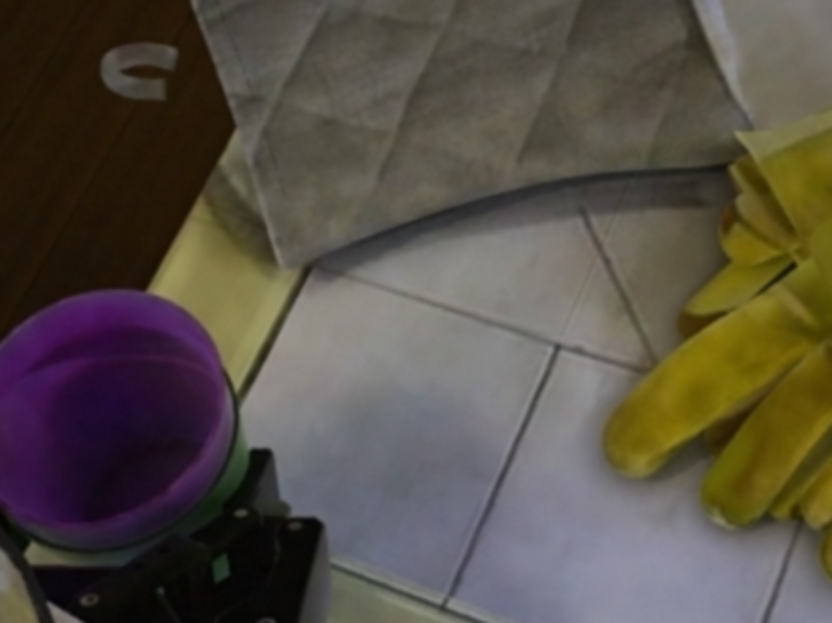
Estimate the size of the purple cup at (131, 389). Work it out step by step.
True size ≈ 7.7 cm
Opposite edges: (10, 511), (200, 321)
Size in the image = √((200 - 10)² + (511 - 321)²) = 269 px
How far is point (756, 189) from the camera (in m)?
0.688
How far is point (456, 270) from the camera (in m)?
0.719
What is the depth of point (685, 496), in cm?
65.9
